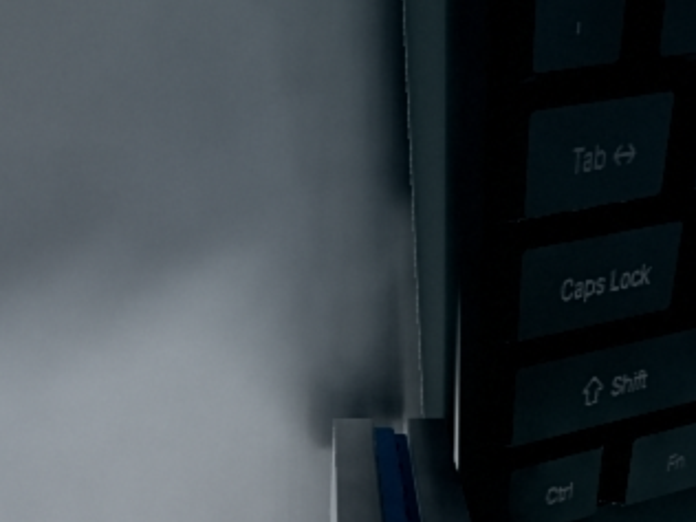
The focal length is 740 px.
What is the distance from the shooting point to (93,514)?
0.381 ft

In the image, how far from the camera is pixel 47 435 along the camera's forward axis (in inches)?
4.36

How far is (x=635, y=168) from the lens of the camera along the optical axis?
0.364ft

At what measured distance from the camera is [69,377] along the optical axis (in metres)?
0.110

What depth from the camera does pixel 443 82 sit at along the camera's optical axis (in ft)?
0.344

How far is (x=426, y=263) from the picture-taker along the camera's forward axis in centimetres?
11.9

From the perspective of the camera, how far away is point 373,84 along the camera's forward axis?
11.8 centimetres

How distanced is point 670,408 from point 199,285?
0.284 feet

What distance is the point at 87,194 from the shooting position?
10.6 centimetres

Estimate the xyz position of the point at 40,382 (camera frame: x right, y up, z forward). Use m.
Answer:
(-0.047, -0.019, 0.109)

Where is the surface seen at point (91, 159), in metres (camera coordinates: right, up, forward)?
(-0.037, 0.014, 0.105)

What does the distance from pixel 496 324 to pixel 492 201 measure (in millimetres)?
19

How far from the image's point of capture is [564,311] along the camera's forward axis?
11.5 cm

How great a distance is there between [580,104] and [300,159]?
40 millimetres

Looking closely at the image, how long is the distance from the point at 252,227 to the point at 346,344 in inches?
1.03

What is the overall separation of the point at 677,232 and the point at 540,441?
40 millimetres

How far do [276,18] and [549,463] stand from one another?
82 mm

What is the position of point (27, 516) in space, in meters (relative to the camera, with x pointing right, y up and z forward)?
(-0.052, -0.042, 0.112)
